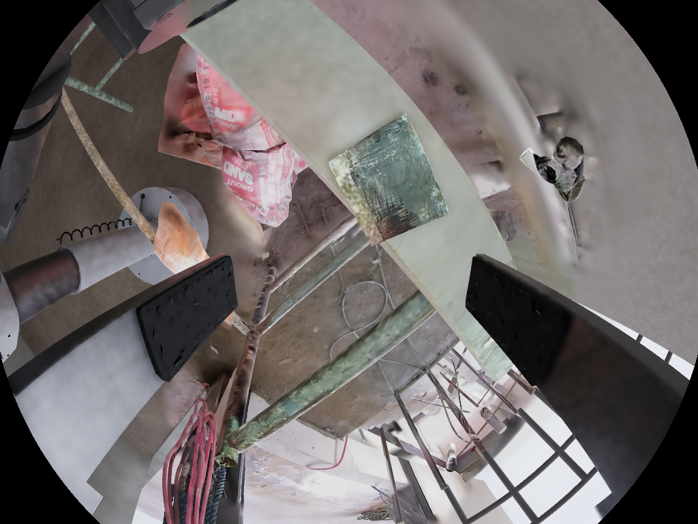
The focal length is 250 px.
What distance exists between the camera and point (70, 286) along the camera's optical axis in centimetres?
38.9

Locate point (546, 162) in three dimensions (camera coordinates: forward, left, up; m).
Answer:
(0.255, -0.280, 0.142)

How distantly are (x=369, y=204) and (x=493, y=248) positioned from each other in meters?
0.158

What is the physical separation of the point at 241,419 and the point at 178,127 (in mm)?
1104

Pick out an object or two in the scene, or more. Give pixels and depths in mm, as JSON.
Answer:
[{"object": "pale green plank", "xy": [316, 59], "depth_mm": 169}, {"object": "green scaffold pipe", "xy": [320, 383], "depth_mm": 314}, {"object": "coiled blue rope", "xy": [215, 503], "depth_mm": 619}, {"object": "weathered teal-green plate", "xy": [408, 195], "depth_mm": 216}, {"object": "coiled pink hose", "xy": [198, 431], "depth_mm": 806}, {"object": "orange sack", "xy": [170, 242], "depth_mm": 572}]

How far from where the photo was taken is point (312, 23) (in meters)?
0.156

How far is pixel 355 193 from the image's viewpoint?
205 mm

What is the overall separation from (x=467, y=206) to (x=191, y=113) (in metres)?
1.099

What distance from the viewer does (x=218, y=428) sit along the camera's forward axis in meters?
1.066

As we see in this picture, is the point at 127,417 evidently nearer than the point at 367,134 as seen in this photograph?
Yes

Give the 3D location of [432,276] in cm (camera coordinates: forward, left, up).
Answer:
(24.3, -8.5, -1.5)

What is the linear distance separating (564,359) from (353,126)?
0.698 ft

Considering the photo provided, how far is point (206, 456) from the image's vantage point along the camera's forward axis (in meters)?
0.712

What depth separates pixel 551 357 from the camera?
0.043 m

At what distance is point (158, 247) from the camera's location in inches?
22.56

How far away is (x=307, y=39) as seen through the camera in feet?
0.528

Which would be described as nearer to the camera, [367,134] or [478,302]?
[478,302]

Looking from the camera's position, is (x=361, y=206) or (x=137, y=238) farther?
(x=137, y=238)
